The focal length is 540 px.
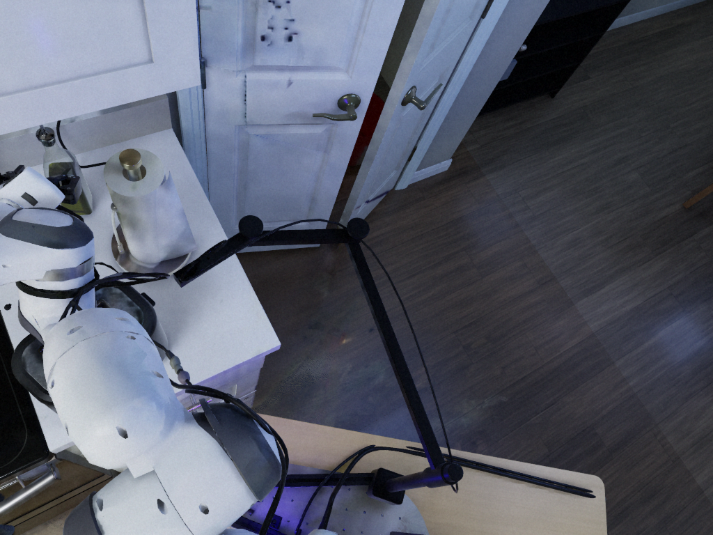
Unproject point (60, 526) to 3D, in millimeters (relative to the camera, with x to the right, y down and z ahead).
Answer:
(-950, 832, 1729)

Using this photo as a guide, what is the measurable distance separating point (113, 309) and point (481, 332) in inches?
76.57

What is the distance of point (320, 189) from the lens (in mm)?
1886

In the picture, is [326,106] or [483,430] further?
[483,430]

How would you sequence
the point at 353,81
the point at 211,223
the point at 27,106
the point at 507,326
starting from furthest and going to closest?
the point at 507,326 > the point at 353,81 > the point at 211,223 > the point at 27,106

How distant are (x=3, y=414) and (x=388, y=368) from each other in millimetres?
1418

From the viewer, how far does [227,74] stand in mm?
1311

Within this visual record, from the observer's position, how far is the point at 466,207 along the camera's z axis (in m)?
2.608

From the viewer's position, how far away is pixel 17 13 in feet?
2.017

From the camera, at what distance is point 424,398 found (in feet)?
7.107

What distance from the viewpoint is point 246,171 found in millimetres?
1708

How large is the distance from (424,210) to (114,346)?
2120mm

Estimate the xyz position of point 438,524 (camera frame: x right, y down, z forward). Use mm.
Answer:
(183, 574, 1200)

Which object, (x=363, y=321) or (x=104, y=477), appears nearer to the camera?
(x=104, y=477)

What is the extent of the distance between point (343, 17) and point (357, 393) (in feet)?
4.559

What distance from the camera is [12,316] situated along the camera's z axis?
3.597 ft

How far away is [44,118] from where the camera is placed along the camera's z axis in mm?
754
